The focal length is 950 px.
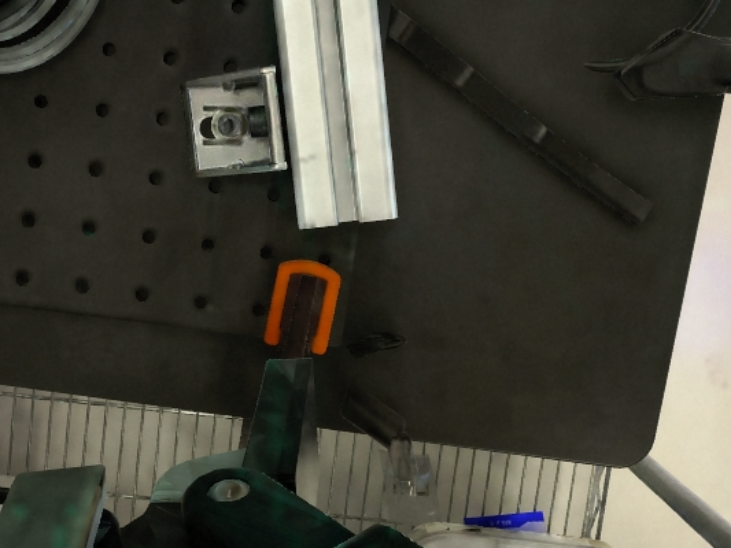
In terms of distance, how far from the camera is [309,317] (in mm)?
400

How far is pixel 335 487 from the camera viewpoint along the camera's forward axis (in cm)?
122.5

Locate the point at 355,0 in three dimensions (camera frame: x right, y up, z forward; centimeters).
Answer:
(-0.4, 10.5, 36.5)

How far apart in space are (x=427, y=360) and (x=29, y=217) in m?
0.189

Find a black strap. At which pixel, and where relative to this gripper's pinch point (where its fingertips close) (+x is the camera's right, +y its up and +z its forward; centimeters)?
(523, 121), offset (3.6, 8.5, 25.4)

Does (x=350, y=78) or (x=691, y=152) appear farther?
(x=691, y=152)

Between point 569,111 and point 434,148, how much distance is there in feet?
0.209

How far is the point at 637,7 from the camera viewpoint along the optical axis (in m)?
0.428

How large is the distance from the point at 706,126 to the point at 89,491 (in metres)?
0.390

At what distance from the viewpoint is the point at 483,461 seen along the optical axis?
4.062ft

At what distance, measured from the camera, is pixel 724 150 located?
121.1cm

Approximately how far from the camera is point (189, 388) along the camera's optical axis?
0.431 meters

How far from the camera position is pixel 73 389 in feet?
1.400

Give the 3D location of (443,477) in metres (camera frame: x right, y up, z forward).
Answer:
(0.101, -0.264, 1.236)

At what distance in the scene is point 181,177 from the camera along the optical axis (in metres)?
0.408

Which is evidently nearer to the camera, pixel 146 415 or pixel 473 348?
pixel 473 348

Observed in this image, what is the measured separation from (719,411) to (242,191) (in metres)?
1.015

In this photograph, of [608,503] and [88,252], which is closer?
[88,252]
